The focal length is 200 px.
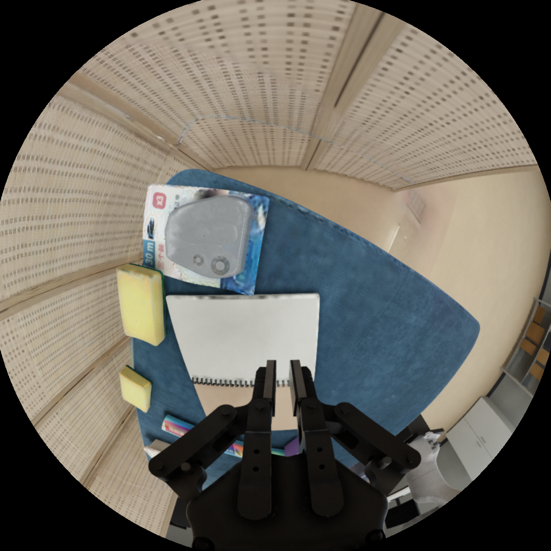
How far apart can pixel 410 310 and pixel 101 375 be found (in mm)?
1203

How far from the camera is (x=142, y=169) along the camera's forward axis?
450 millimetres

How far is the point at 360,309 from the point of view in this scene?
0.839 feet

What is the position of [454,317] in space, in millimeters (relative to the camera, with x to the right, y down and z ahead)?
(344, 80, 259)

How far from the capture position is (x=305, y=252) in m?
0.238

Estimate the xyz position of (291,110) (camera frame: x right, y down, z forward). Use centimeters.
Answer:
(4.0, -40.2, 36.0)

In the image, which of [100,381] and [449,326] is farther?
[100,381]

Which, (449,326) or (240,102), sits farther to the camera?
(240,102)

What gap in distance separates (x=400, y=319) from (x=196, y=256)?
0.305m

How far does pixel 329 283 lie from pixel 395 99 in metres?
0.394

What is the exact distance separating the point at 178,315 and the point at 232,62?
1.422 ft

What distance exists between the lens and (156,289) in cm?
23.2

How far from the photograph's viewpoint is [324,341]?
0.883ft

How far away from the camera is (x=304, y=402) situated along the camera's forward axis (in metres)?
0.093

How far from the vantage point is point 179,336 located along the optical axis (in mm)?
264

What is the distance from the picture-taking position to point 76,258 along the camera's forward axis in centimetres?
35.3

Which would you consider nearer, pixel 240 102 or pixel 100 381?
pixel 240 102
